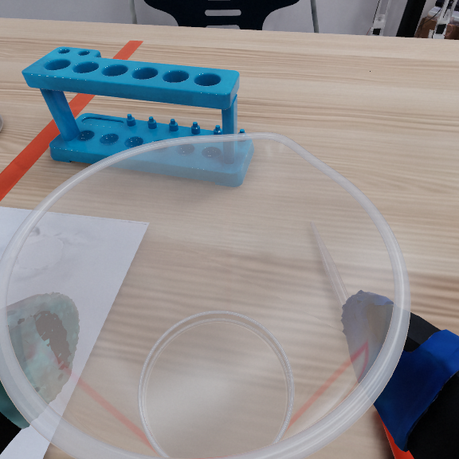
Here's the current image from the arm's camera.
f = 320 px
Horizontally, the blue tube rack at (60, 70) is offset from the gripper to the left.
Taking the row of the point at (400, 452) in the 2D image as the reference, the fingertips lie above it.
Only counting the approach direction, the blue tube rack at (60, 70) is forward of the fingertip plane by 179 mm.
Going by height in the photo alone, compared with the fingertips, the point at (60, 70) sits higher.
